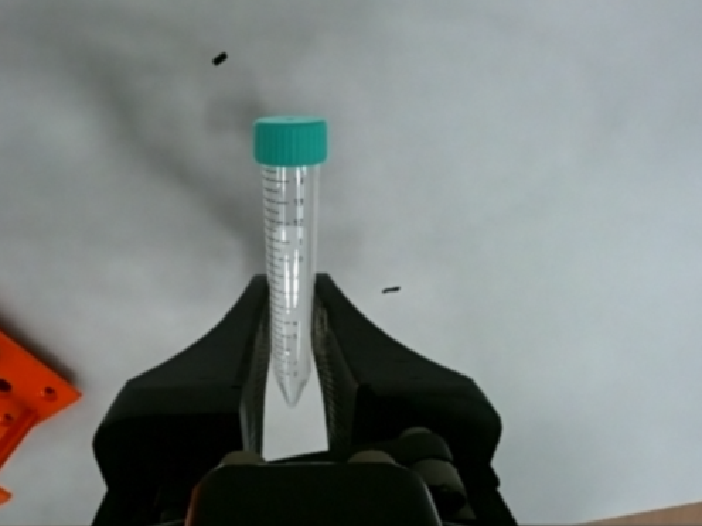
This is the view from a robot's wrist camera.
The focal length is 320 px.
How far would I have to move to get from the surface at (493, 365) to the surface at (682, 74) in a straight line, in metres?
0.147
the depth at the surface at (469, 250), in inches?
6.5
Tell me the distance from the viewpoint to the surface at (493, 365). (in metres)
0.204
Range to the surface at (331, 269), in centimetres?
15.4
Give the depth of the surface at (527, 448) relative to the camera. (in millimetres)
247
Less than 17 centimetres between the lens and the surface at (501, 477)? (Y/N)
N
